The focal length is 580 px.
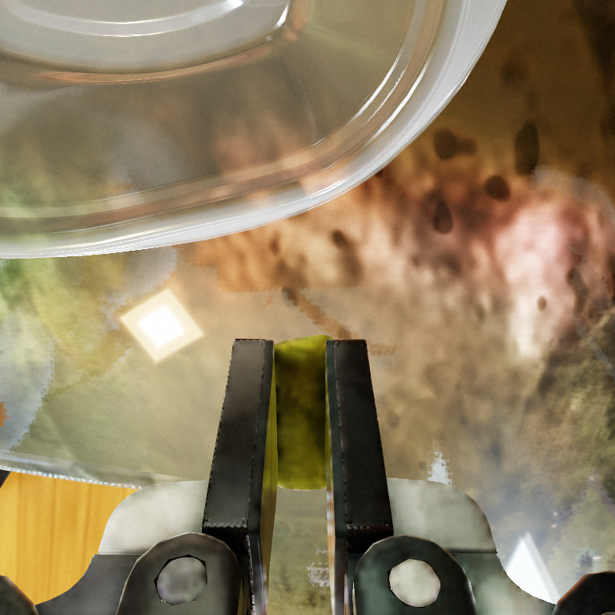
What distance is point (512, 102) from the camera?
18.1 centimetres

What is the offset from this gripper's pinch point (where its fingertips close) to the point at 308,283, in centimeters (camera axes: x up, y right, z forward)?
(2.2, 0.1, 10.2)

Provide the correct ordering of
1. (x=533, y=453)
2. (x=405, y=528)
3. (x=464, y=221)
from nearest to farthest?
(x=405, y=528)
(x=464, y=221)
(x=533, y=453)

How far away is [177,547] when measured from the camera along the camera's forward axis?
6.1cm

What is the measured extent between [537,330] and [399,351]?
51mm

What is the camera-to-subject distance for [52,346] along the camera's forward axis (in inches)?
8.31

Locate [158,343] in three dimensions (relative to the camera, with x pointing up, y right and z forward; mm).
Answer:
(-13, -54, 212)

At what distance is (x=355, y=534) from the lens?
0.065 metres

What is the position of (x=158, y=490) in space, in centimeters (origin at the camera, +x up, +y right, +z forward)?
(-2.3, -1.9, 7.4)

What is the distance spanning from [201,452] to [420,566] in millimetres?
184

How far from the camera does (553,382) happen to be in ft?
0.732

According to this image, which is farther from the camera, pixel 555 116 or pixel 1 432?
pixel 1 432

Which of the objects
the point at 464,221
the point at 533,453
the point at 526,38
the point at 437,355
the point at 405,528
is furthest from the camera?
the point at 533,453

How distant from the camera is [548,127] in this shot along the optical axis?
0.604ft

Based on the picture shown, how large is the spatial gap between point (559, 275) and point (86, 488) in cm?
140.9

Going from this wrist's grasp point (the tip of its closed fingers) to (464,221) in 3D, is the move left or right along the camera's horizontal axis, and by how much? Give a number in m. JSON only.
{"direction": "right", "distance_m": 0.054}

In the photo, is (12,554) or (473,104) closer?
(473,104)

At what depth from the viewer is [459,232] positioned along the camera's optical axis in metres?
0.198

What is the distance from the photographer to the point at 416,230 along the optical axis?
7.75 inches

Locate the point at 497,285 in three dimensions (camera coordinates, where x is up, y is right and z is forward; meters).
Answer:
(0.008, 0.068, 0.206)

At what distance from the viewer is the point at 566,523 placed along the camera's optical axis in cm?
25.3

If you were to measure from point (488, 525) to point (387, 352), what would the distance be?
0.483ft

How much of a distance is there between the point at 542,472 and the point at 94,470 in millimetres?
184

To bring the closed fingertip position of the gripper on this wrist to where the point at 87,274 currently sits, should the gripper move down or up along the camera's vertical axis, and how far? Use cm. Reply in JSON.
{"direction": "up", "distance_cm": 2.5}

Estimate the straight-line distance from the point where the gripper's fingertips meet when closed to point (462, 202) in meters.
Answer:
0.116

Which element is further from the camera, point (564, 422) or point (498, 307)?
point (564, 422)

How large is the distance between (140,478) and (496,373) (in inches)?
5.85
